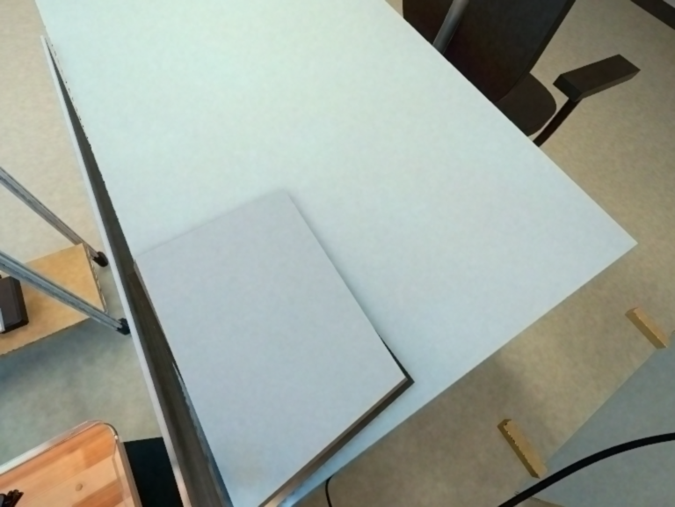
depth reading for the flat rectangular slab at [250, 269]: 40.0 centimetres.
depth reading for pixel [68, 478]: 42.1 centimetres.
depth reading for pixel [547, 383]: 112.9 centimetres.
